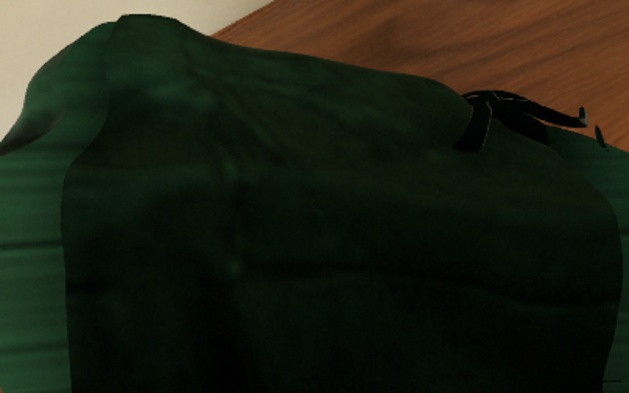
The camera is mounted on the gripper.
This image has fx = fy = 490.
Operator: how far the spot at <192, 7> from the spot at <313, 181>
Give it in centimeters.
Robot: 34.6
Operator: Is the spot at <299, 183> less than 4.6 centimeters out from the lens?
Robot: no
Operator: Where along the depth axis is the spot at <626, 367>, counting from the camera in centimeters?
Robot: 9.4
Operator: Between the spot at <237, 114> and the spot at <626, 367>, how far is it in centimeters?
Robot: 8.4
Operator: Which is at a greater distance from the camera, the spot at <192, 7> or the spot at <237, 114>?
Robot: spot at <192, 7>
